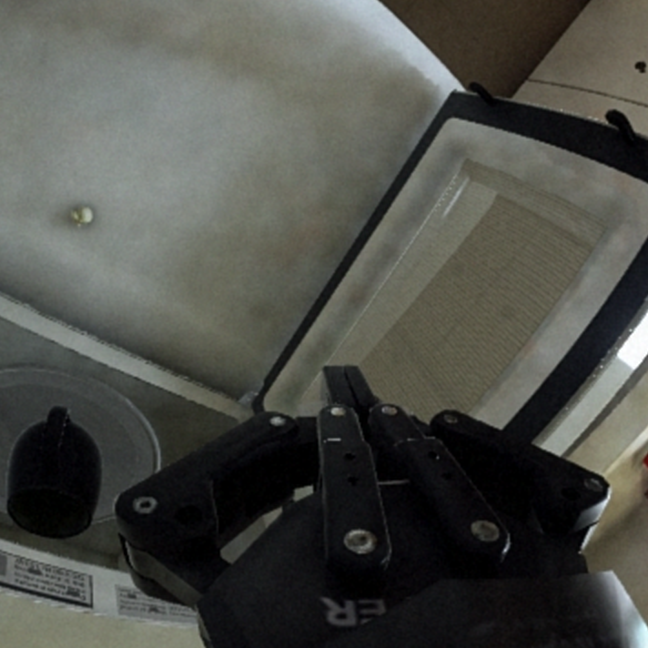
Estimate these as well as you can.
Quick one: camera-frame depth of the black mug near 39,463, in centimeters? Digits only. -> 31.8
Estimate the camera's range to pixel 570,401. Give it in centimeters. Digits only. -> 21.3
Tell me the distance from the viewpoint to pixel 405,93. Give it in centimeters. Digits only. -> 40.2
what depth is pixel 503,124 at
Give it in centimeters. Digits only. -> 32.2
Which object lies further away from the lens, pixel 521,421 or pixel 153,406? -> pixel 153,406
